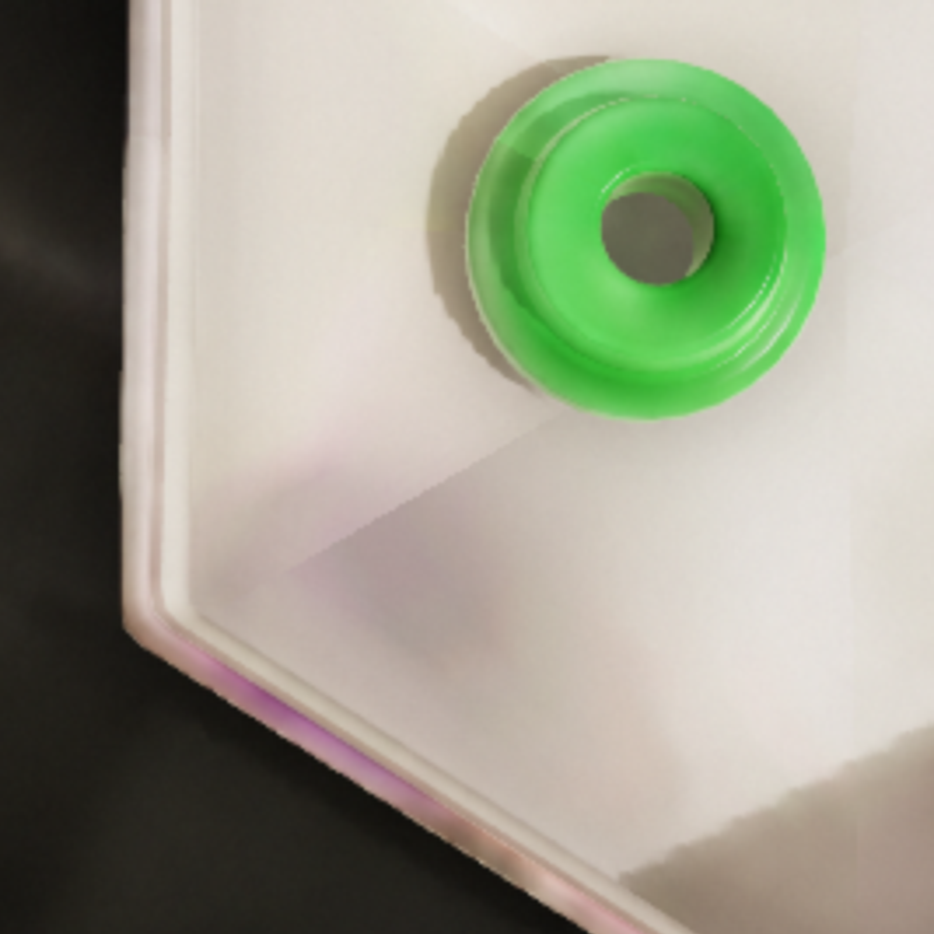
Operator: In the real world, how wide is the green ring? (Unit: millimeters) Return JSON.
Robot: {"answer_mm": 32}
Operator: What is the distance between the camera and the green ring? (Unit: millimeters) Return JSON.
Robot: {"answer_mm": 215}
